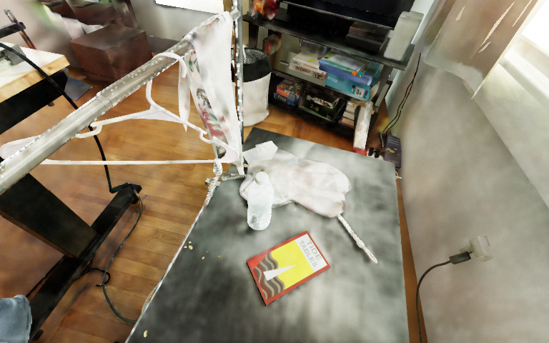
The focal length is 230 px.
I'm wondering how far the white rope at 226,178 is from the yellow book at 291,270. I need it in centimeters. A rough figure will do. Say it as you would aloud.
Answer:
Thirty-four centimetres
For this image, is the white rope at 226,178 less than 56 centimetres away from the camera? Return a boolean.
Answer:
False
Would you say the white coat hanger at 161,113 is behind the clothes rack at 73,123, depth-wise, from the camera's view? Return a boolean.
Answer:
True
